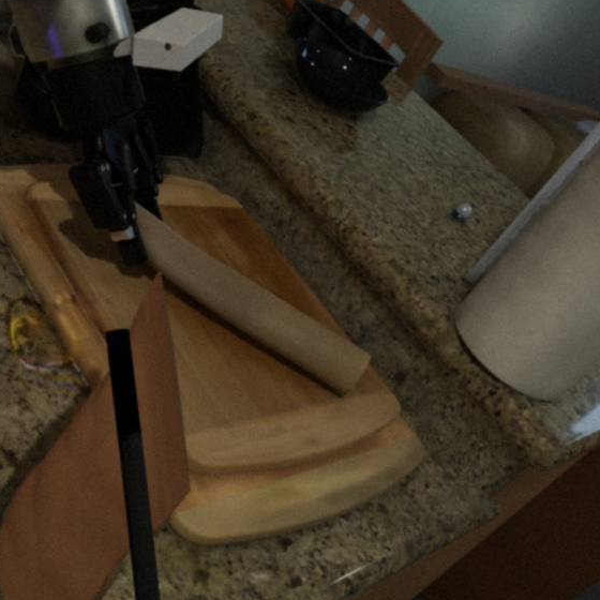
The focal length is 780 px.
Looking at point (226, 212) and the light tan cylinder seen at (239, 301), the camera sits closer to the light tan cylinder seen at (239, 301).
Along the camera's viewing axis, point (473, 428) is 0.80 m out.
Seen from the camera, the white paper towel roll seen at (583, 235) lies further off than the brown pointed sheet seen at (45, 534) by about 0.26 m.
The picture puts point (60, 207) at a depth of 0.72 m.
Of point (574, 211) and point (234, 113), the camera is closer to point (574, 211).
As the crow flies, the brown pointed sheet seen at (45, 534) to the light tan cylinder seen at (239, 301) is 0.31 m.
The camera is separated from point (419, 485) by 0.76 m.
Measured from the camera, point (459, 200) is 1.08 m away.
